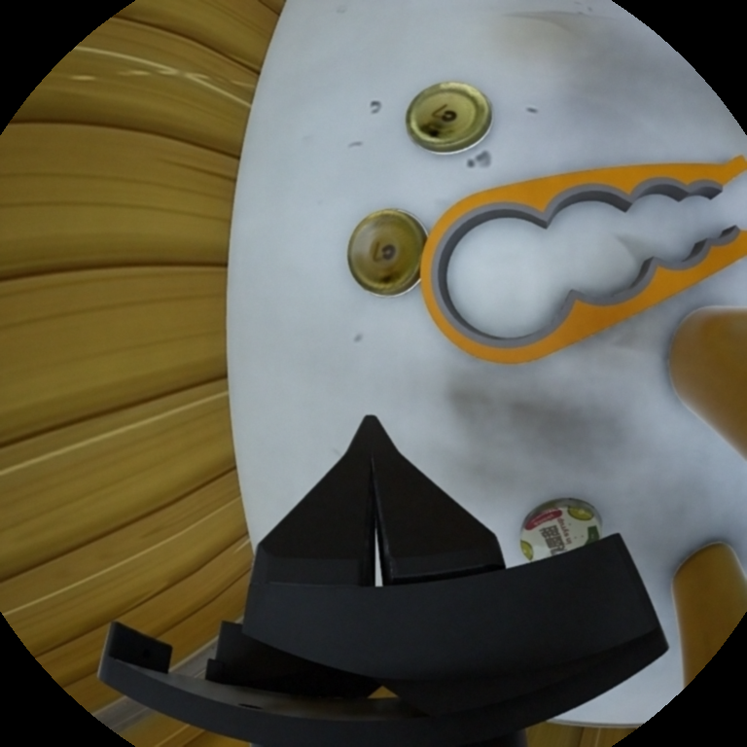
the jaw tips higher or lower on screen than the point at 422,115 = lower
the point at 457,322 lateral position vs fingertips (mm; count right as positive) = 47
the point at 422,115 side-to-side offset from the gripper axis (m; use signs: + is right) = 0.036
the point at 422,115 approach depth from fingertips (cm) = 11.5
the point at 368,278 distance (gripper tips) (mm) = 105
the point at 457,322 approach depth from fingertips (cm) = 5.3
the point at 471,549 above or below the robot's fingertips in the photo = below
